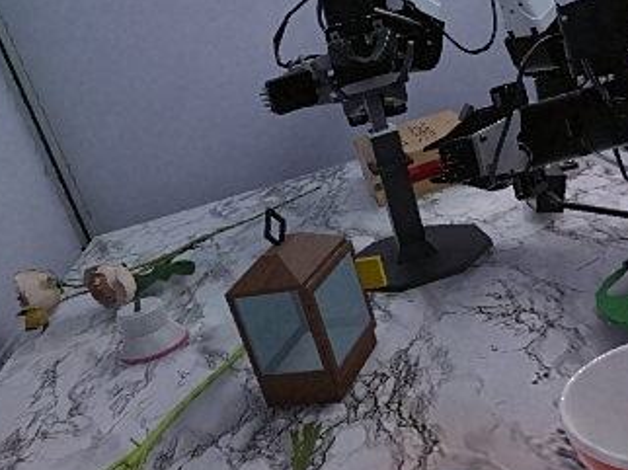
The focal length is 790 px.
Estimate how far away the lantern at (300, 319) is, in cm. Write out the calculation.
True size: about 13.5 cm
Edge pixels: (263, 397), (340, 236)
Size in the image = sqrt((340 - 263)^2 + (397 - 236)^2) = 178 px
Depth = focal length * true size / size in the image = 790 * 13.5 / 178 = 59.9 cm
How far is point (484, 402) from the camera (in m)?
0.529
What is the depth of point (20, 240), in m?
1.095
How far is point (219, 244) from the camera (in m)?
1.053
